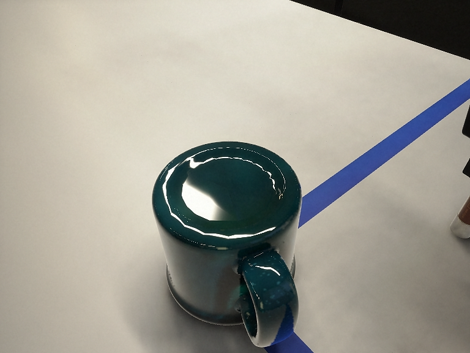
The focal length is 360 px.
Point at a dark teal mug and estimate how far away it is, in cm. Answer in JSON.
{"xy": [214, 230], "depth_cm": 20.5}
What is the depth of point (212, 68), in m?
0.539
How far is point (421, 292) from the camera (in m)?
0.274
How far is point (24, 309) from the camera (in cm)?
27.3
